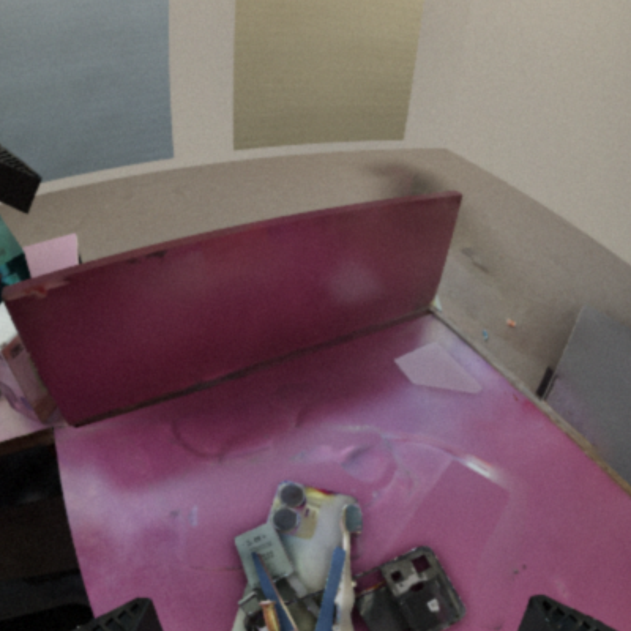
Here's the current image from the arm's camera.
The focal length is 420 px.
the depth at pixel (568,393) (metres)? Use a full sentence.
From where the picture was taken, pixel (568,393) is about 1.45 m away.
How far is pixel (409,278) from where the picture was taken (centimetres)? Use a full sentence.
The depth of pixel (409,278) is 52 cm.
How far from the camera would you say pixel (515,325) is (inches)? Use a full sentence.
The camera sees pixel (515,325) at a depth of 74 in.
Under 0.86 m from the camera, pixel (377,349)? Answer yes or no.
Yes
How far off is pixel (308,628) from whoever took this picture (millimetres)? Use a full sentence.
The depth of pixel (308,628) is 264 mm.
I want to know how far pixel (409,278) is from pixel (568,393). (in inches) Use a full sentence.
The estimated distance from pixel (568,393) to pixel (409,278) is 53 in.
